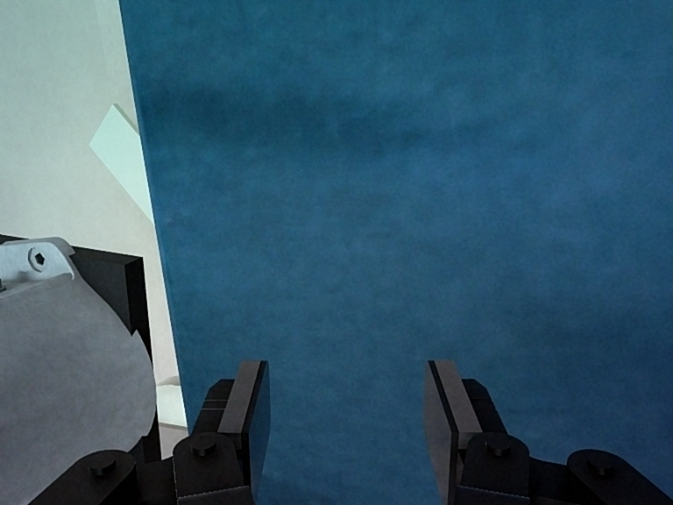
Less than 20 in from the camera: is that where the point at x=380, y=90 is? yes
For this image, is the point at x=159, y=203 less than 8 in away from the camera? no
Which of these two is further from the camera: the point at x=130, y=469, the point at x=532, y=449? the point at x=532, y=449
